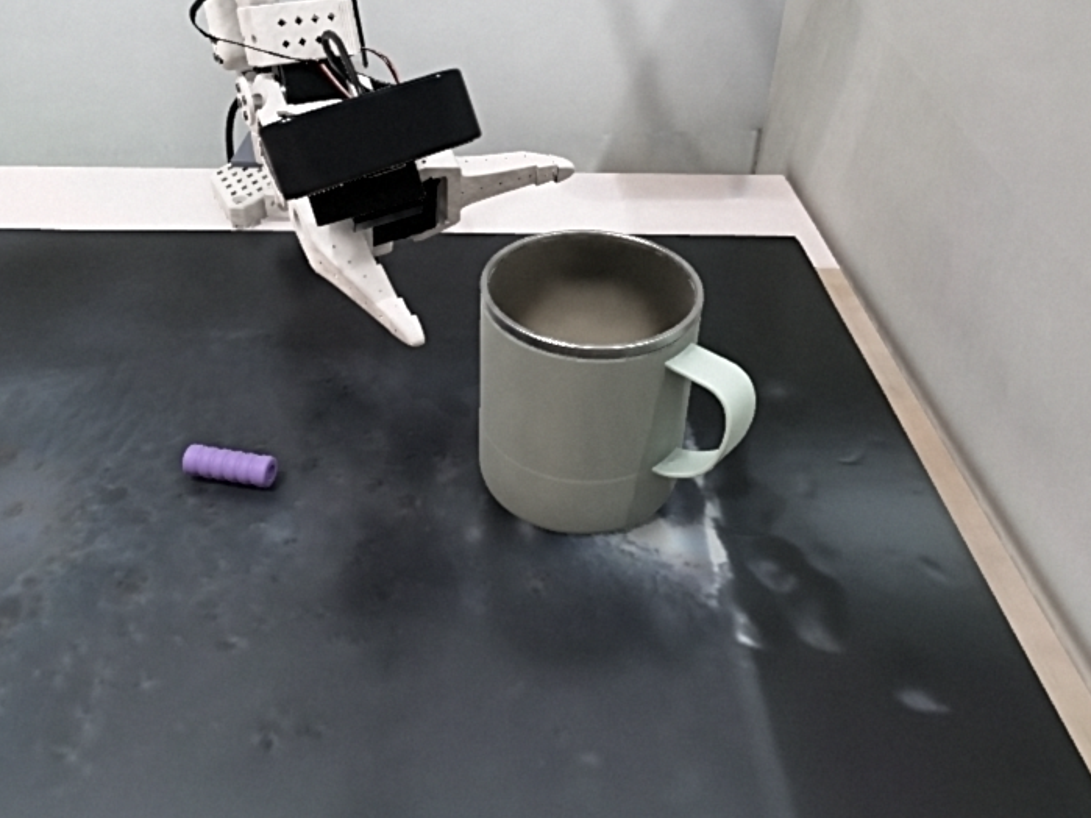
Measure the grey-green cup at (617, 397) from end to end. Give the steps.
Real span ≈ 12.4 cm
Endpoints: (617, 232), (617, 530)
Apparent span = 530 − 232 = 298 px
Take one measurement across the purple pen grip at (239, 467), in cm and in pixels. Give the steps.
Real span ≈ 3.8 cm
Endpoints: (182, 458), (276, 473)
Apparent span = √((276 − 182)² + (473 − 458)²) = 95 px
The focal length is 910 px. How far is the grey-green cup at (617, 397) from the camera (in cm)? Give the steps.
Depth = focal length × real span ÷ apparent span = 910 × 12.4 ÷ 298 = 37.9 cm
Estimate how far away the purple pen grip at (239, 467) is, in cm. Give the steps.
Depth = focal length × real span ÷ apparent span = 910 × 3.8 ÷ 95 = 36.4 cm
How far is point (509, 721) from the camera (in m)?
0.30
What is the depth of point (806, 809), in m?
0.28
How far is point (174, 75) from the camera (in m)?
0.68
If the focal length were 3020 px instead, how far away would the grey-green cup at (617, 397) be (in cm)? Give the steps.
Depth = focal length × real span ÷ apparent span = 3020 × 12.4 ÷ 298 = 125.7 cm
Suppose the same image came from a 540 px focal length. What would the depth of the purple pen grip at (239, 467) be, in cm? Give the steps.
Depth = focal length × real span ÷ apparent span = 540 × 3.8 ÷ 95 = 21.6 cm
